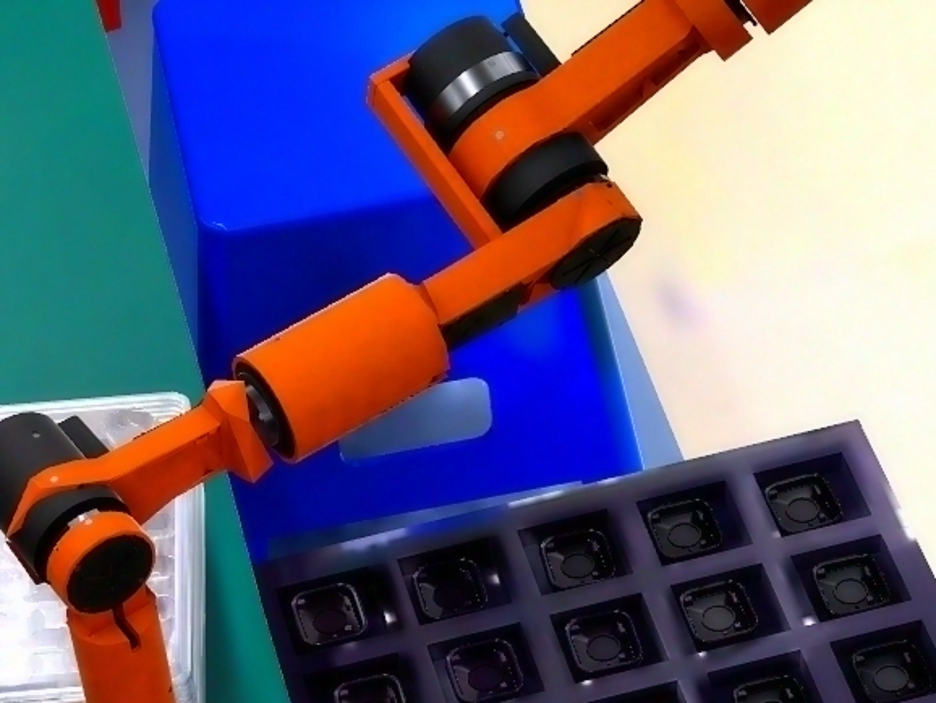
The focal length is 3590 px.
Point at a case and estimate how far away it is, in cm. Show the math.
Location: (470, 676)
Edge pixels: (450, 681), (519, 664)
Apparent span = √((519 - 450)² + (681 - 664)²) = 71 px
Physical span ≈ 4.8 cm
Distance = focal length × physical span / apparent span = 3590 × 4.8 / 71 = 242.7 cm
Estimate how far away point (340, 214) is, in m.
2.775
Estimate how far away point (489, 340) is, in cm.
288.1
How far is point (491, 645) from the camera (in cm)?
239.6
